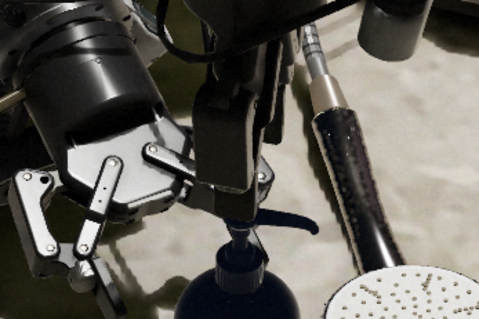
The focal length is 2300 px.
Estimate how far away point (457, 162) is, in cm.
157.7
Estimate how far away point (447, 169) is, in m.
1.571
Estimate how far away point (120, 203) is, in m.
1.332
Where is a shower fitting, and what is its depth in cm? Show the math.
Pixel: (325, 98)
Opposite edges: (309, 87), (337, 81)
Span in the image = √((337 − 309)² + (87 − 81)²) = 29 px
True span ≈ 2.0 cm
Depth = focal length × true span / span in the image = 2300 × 2.0 / 29 = 158.6 cm
